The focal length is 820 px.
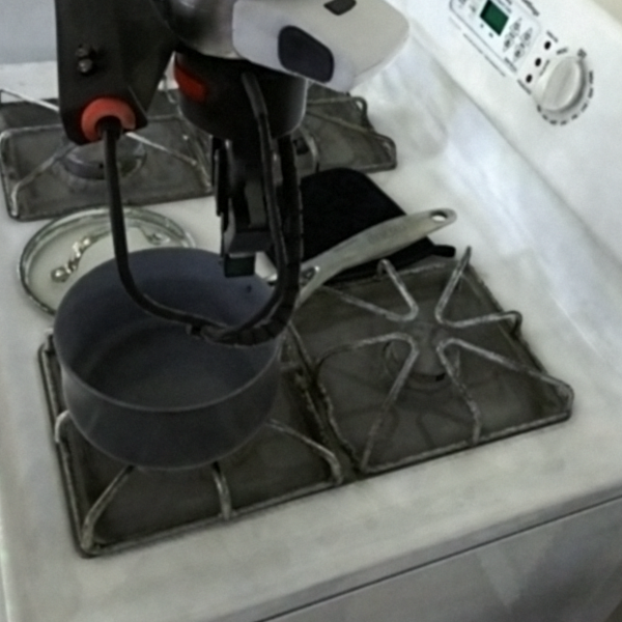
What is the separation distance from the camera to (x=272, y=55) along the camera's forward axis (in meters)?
0.417

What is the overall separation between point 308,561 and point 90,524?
15.9cm

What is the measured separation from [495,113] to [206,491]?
0.468 metres

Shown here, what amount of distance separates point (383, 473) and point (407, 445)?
0.056m

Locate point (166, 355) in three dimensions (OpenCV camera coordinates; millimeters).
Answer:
(-120, 37, 702)

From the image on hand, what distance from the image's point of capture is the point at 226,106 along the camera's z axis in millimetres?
454

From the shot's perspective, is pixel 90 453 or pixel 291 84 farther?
pixel 90 453

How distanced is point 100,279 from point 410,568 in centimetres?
33.4

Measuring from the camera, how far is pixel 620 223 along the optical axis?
0.692m

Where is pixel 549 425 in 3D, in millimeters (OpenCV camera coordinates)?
(217, 104, 735)

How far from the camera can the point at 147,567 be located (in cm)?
61.3

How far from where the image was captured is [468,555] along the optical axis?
676mm

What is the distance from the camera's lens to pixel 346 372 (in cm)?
78.4

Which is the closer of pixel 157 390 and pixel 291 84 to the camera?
pixel 291 84

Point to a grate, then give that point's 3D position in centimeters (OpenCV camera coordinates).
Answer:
(86,535), at (-15.9, 16.0, 60.1)

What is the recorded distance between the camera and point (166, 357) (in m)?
0.701

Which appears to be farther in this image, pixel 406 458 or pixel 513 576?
pixel 513 576

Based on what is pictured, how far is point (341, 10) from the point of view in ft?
1.353
